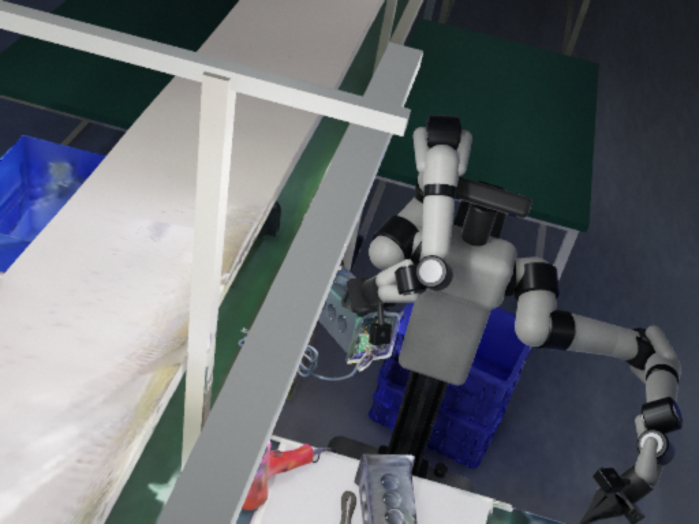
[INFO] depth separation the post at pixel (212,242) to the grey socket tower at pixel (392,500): 0.39 m.
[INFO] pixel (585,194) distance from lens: 3.08 m.
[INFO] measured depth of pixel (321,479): 2.03 m.
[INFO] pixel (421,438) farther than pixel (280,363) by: 1.53 m.
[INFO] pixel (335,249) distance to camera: 1.11 m.
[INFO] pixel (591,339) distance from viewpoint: 1.92 m.
